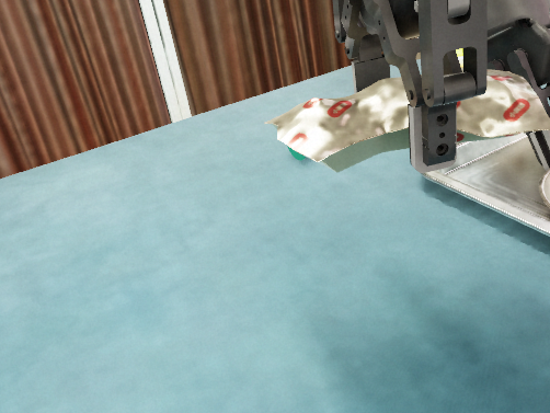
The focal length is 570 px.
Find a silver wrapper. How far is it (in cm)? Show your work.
Position in the image: (373, 110)
Endpoints: (332, 98), (351, 166)
Span in the image = √((351 − 332)² + (166 − 98)²) = 71 px
True span ≈ 4.0 cm
Distance = focal length × true span / span in the image = 570 × 4.0 / 71 = 32.1 cm
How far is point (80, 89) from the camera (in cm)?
82.6
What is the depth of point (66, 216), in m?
0.617
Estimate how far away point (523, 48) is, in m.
0.467
